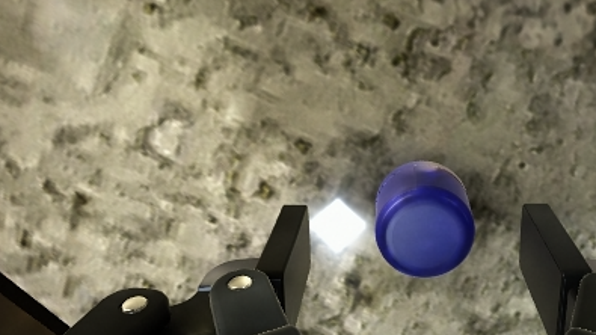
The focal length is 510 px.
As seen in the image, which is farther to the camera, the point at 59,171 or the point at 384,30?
the point at 59,171

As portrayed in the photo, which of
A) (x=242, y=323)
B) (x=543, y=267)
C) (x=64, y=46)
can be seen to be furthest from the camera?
(x=64, y=46)

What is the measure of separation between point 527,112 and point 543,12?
3.2 cm

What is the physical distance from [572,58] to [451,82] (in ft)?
0.126

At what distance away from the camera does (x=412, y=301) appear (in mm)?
185

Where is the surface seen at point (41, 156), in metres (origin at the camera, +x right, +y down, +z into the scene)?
(-0.082, -0.005, 0.189)

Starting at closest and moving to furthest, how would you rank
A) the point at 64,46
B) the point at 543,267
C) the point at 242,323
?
1. the point at 242,323
2. the point at 543,267
3. the point at 64,46

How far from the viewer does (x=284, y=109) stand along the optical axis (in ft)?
0.551

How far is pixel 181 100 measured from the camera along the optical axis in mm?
173

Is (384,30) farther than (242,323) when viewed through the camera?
Yes

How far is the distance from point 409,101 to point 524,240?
0.178ft

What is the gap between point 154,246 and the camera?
0.194 meters

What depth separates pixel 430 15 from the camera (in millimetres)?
149

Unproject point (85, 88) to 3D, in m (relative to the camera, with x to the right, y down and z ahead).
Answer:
(-0.066, -0.026, 0.177)

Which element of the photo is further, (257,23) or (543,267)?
(257,23)

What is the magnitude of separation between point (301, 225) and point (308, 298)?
60mm

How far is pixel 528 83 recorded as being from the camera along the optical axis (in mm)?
150

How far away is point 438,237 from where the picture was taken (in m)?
0.149

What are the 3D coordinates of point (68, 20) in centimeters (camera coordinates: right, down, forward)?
(-6.9, -4.6, 17.0)

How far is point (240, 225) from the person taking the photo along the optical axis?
0.186m

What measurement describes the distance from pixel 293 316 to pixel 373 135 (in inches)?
2.45

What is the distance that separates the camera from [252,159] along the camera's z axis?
176 mm
